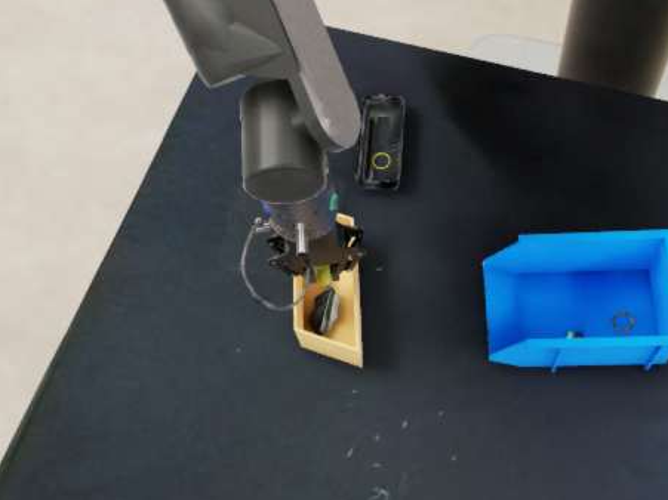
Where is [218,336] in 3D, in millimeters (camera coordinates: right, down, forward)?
(-119, 89, 938)

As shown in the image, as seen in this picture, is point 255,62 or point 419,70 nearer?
point 255,62

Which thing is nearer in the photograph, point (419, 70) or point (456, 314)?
point (456, 314)

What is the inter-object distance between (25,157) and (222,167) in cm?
106.7

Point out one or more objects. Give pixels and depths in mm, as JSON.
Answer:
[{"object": "black open container", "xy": [382, 114], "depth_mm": 1023}, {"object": "blue parts bin", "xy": [559, 272], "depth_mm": 923}]

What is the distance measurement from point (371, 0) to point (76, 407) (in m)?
1.349

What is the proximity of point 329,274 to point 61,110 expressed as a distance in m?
1.279

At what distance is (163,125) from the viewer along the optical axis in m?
1.935

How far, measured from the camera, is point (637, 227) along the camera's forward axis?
0.939 meters

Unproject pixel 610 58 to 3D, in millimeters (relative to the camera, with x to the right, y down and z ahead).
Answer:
(321, -223, 1051)

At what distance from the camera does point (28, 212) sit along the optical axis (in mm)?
1881

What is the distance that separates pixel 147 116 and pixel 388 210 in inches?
43.46

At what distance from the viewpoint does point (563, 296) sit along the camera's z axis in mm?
913

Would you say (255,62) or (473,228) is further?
(473,228)

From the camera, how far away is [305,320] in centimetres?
93.1

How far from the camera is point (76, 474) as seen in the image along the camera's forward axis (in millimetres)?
895

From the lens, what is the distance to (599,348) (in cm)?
83.7

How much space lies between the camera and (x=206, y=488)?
0.876 meters
